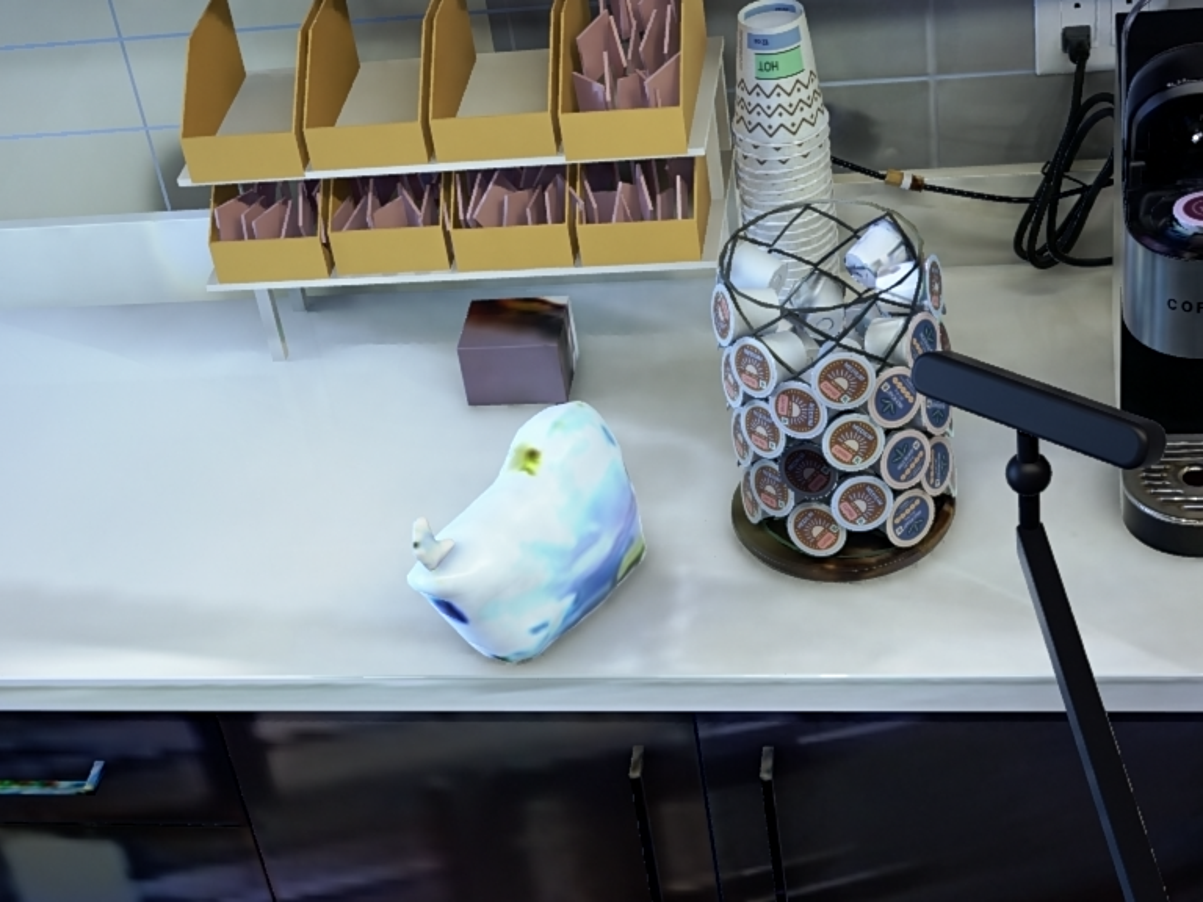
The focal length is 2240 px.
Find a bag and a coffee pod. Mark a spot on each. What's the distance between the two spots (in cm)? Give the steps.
Bag: pixel (505, 581), depth ~ 183.2 cm
Coffee pod: pixel (1194, 205), depth ~ 172.1 cm
Offset in the image plane ~ 60.5 cm
Depth offset = 183.2 - 172.1 = 11.1 cm
Straight-line distance = sqrt(offset in the image plane**2 + depth offset**2) = sqrt(60.5**2 + 11.1**2) = 61.5 cm
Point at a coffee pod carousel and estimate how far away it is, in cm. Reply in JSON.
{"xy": [780, 486], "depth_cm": 186.6}
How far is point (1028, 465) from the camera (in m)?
1.434
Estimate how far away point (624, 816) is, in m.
1.972
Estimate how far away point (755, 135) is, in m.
2.040
